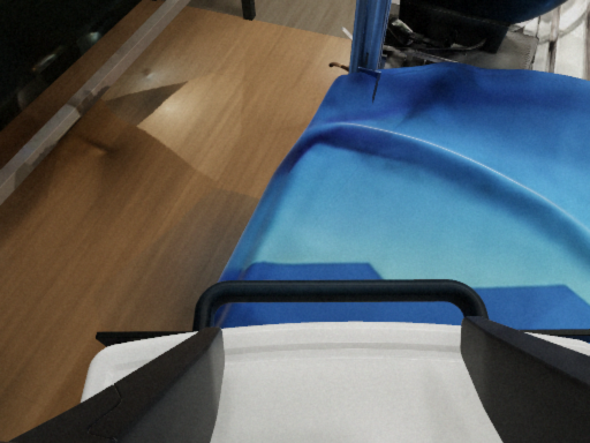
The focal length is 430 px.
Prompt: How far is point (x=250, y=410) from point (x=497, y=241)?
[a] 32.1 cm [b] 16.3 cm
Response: a

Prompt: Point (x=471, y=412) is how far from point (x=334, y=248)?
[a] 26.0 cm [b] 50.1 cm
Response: a

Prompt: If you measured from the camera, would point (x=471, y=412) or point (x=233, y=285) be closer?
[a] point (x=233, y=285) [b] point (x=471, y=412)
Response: b

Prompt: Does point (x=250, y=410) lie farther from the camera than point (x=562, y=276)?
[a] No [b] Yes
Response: a

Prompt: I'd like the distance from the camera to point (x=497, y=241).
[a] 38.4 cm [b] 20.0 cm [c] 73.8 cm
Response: a

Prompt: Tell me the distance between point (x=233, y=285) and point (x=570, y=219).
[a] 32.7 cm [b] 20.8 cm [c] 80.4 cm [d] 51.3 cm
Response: a

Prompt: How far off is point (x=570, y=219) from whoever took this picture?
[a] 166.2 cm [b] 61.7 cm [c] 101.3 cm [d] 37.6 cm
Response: d

